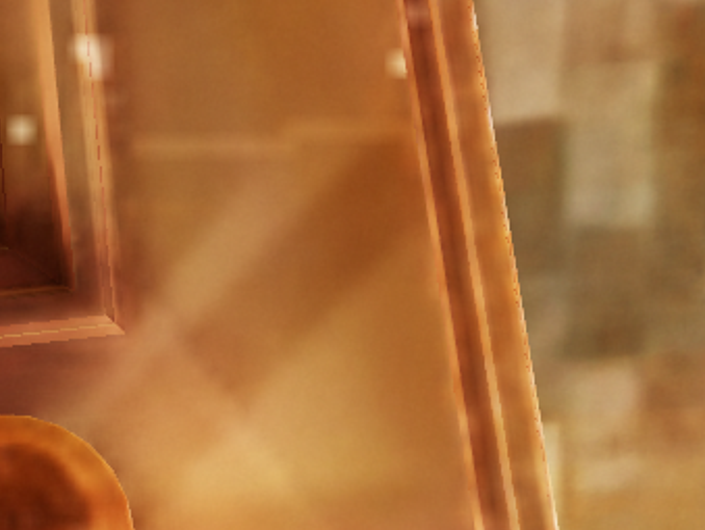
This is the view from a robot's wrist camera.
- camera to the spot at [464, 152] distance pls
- 23.2 centimeters.
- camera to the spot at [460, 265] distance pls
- 22.4 centimeters.
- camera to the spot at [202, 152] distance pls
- 22.5 centimeters.
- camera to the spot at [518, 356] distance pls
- 22.4 centimeters.
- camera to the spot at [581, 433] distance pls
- 104.8 centimeters.
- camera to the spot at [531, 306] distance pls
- 99.9 centimeters.
